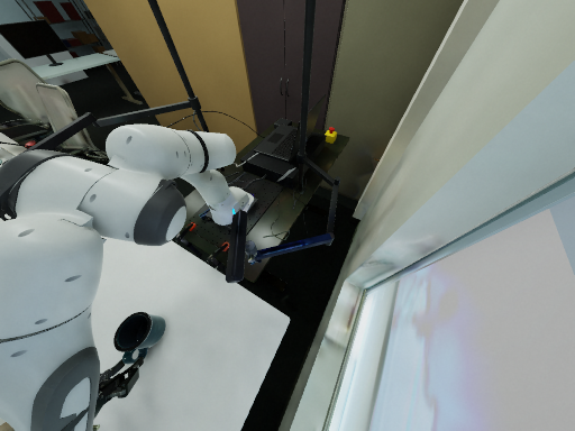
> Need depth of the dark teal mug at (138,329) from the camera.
In camera coordinates, the dark teal mug at (138,329) has a depth of 1.9 ft.
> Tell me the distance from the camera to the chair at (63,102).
From the lens, the chair at (63,102) is about 4.2 ft away.
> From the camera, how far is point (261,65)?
Relative to the camera, point (261,65) sits at a depth of 4.7 ft.
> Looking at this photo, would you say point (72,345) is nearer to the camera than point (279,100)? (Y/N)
Y
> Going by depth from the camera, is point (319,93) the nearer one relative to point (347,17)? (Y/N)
N
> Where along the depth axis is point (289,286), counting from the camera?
Point (289,286) has a depth from the camera of 4.8 ft.
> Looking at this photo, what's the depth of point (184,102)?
From the look of it, point (184,102) is 2.4 ft from the camera.
